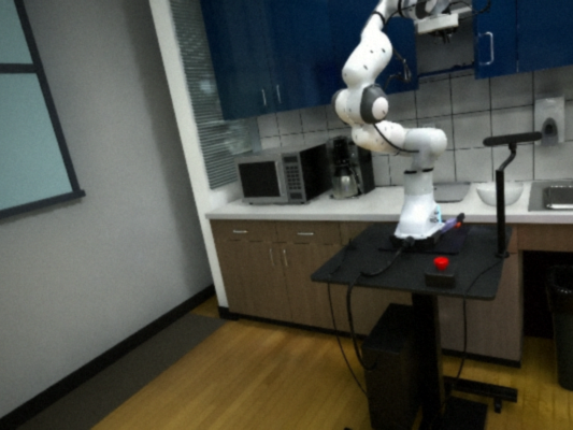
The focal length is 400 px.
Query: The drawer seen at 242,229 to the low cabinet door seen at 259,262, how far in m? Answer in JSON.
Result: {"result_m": 0.24}
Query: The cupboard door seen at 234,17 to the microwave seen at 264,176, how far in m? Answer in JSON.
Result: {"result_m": 0.97}
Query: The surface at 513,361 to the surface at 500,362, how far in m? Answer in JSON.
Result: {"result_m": 0.06}
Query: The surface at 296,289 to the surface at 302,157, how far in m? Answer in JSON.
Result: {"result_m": 0.82}
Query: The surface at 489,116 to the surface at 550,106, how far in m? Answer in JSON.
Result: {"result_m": 0.30}
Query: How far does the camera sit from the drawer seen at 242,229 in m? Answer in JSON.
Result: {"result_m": 2.57}
